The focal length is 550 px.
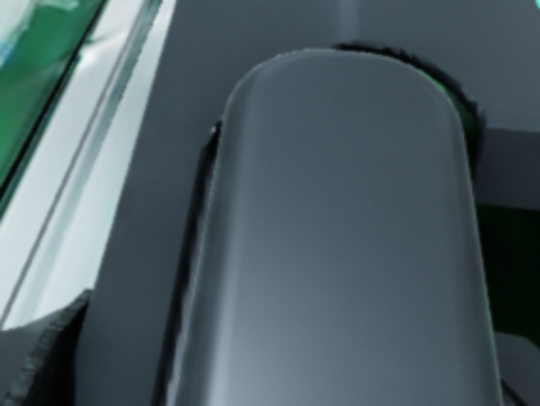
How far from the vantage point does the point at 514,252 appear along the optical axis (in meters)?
0.188

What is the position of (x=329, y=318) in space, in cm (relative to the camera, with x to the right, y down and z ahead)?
(0.8, 1.6, 7.4)

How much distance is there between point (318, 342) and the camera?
7.1cm

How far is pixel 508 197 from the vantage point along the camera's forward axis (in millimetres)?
107

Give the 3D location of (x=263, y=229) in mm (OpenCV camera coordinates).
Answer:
(-1, 4, 81)

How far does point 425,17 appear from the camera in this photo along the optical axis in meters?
0.120

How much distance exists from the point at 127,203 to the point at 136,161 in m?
0.012

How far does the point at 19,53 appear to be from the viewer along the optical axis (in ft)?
0.782

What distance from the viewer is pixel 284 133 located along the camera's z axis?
9.3 centimetres

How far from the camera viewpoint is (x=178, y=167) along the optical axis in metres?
0.113

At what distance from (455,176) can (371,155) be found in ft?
0.044

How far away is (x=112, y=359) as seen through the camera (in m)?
0.090

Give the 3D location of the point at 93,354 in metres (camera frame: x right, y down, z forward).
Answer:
(-0.031, 0.027, 0.092)

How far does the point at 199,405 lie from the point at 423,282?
35 millimetres

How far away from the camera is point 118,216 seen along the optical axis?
111 mm
